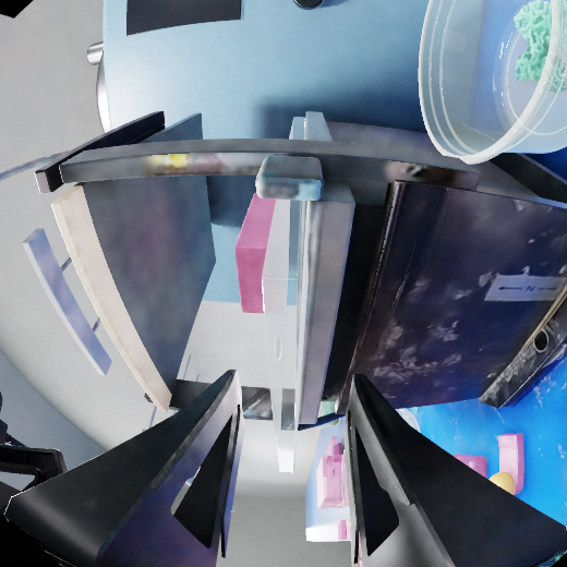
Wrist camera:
Before grasping point (400, 154), what lateral and vertical alignment move is needed?
I'd say 35 mm right and 74 mm up.
Closer to the TCP: point (311, 117) or point (328, 156)?
Go with point (328, 156).
Before approaching the press machine at (430, 253), how far must I move horizontally and vertically to be lined up?
48 mm right and 41 mm up.
